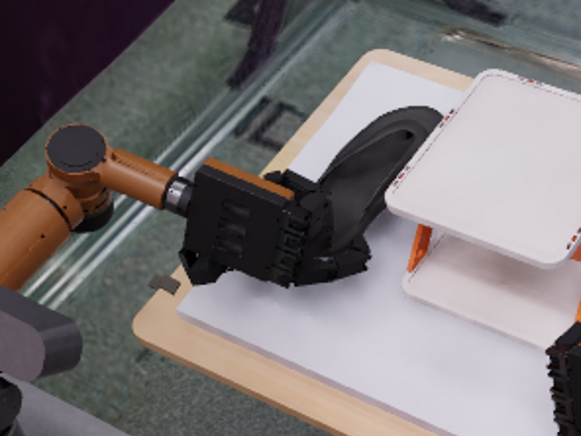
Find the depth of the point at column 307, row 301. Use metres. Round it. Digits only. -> 2.2
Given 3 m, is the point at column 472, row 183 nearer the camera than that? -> yes
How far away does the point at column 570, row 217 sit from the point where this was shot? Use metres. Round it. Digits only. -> 2.0
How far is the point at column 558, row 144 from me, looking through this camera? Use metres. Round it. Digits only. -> 2.0
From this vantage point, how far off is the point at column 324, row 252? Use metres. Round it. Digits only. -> 2.1
